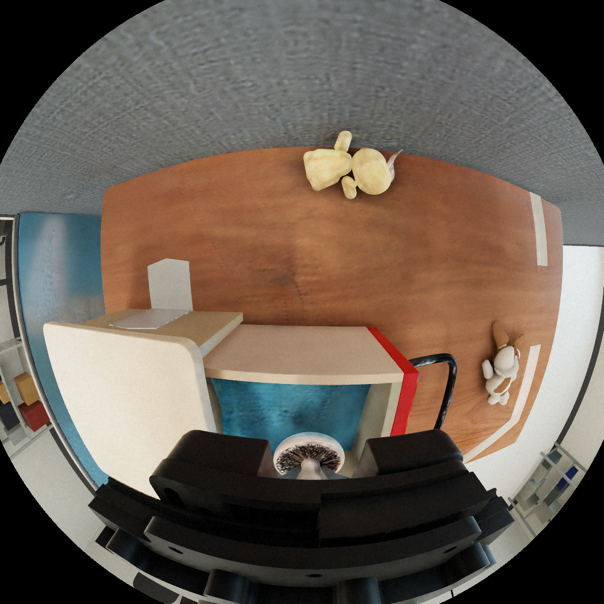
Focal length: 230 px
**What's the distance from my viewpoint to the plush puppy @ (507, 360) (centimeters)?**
16.6cm.

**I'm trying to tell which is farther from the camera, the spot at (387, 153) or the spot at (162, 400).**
The spot at (387, 153).

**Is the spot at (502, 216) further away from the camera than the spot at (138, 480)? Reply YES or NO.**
YES.

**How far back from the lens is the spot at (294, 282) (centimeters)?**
18.3cm.

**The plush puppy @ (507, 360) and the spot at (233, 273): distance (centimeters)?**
28.6cm.

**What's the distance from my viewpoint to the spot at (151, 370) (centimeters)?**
8.9cm.

